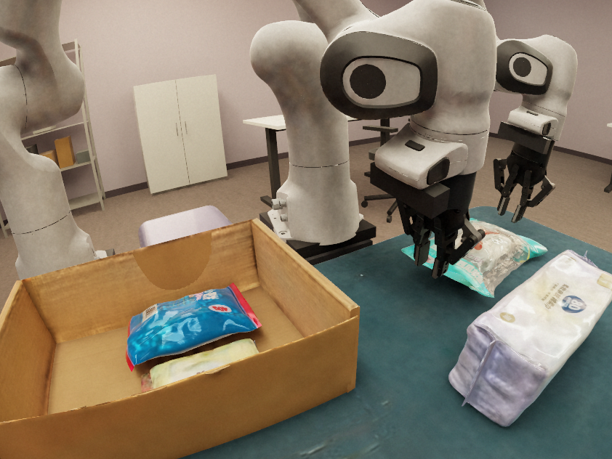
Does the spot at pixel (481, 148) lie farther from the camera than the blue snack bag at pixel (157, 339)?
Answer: No.
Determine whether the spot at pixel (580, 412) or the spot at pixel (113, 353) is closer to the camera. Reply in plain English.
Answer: Of the spot at pixel (580, 412) and the spot at pixel (113, 353), the camera is closer to the spot at pixel (580, 412).
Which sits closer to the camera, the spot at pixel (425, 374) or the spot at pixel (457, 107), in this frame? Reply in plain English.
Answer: Between the spot at pixel (457, 107) and the spot at pixel (425, 374), the nearer to the camera turns out to be the spot at pixel (457, 107).
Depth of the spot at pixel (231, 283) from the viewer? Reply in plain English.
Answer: The range from the camera to the spot at pixel (231, 283) is 51.5 cm.
